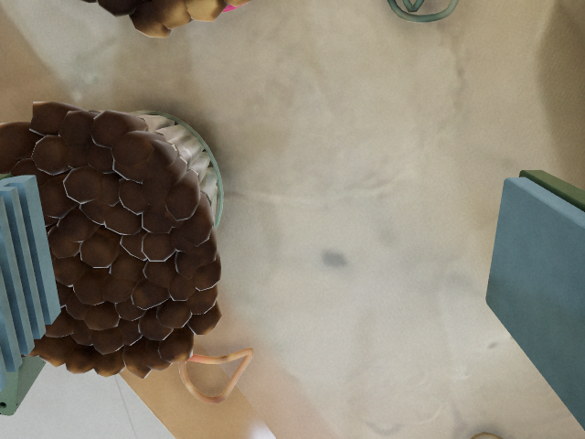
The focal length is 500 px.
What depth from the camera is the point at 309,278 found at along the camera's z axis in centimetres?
18.6

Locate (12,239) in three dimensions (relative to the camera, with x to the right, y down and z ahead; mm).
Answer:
(-40, 3, 72)

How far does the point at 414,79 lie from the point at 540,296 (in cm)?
10.7

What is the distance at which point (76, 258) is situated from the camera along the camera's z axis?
0.382ft

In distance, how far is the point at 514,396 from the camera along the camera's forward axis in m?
0.213

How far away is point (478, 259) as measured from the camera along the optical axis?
0.187m

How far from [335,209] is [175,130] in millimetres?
63

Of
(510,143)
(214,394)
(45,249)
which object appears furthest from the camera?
(214,394)

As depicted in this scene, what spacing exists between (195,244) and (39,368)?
943 millimetres

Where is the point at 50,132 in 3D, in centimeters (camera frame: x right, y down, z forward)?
(-5.1, -1.8, 10.5)

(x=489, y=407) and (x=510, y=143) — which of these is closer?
(x=510, y=143)

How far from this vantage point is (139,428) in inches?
45.52

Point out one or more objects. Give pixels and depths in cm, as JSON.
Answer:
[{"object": "pale orange rubber band", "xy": [183, 373], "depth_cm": 19.5}, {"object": "green rubber band", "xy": [420, 18], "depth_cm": 14.6}]

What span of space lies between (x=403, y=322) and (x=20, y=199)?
15.4cm

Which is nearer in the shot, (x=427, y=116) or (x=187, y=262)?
(x=187, y=262)

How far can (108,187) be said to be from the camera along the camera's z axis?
0.109m

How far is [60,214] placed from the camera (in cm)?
11.0

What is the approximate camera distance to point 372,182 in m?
0.173
